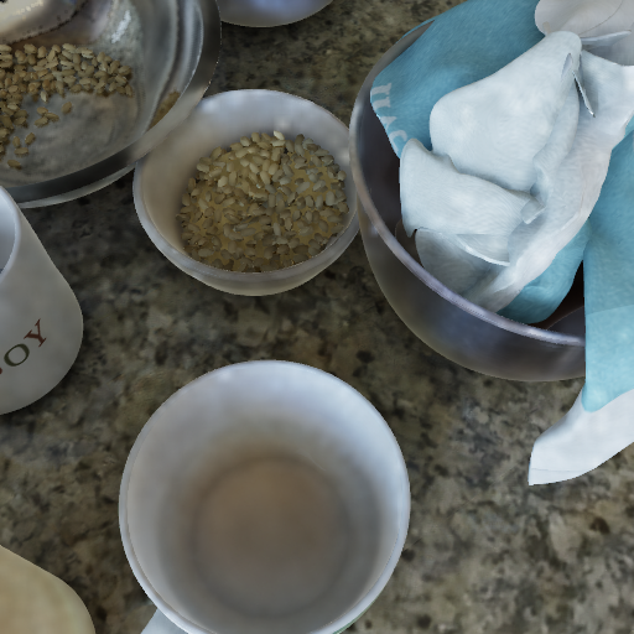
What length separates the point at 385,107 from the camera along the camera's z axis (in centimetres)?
34.6

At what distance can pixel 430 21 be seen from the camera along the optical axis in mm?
379

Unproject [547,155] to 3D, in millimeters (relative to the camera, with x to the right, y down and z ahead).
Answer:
(96, -67, 310)

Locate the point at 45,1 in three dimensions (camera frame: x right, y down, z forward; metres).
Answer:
(-0.192, -0.222, 0.525)

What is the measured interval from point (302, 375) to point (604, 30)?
19.9 cm

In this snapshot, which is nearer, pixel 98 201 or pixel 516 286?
pixel 516 286

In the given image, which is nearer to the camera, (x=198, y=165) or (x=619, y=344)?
(x=619, y=344)

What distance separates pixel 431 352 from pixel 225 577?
0.557 ft

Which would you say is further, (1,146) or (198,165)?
(1,146)

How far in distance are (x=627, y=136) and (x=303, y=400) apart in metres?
0.192

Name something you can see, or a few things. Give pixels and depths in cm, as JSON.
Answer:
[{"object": "grey pot", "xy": [425, 312], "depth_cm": 34.1}, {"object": "steel bowl", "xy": [139, 36], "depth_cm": 51.8}]

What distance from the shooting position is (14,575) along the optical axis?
26.2cm

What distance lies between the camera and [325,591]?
1.192ft

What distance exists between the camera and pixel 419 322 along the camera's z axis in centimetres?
35.6

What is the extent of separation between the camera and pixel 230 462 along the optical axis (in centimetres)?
38.9

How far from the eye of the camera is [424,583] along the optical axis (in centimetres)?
37.5

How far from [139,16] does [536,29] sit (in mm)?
293

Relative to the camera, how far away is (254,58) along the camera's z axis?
1.773 feet
